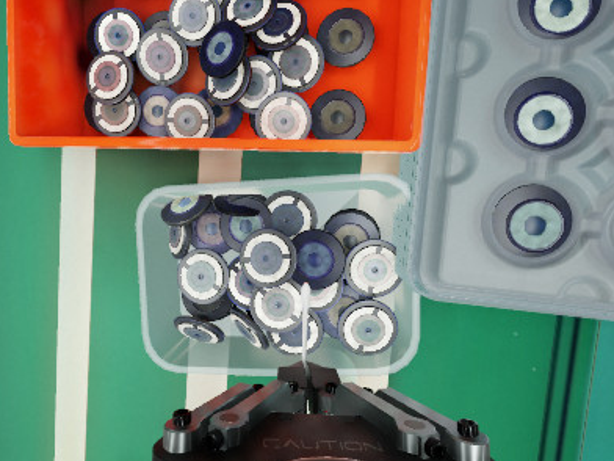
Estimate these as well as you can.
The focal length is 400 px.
<question>From the camera, how far is the surface at x=334, y=392 (millimeters)?</question>
<answer>153 mm</answer>
<question>From the surface at x=387, y=123, how far is the surface at x=309, y=430 (millimeters)?</question>
<answer>292 mm</answer>
<question>How long would a straight line from the surface at x=133, y=177 to the surface at x=334, y=392 be (millimeters)?</question>
<answer>319 mm</answer>
<question>Of the surface at x=46, y=143 and the surface at x=387, y=123, which sits deeper in the scene?</question>
<answer>The surface at x=387, y=123</answer>
<question>Between the surface at x=309, y=430 and the surface at x=16, y=284, what's closest to the camera?</question>
<answer>The surface at x=309, y=430</answer>
<question>Give me the range from the camera to the surface at x=133, y=177. Use millimeters.</question>
<answer>385 mm</answer>
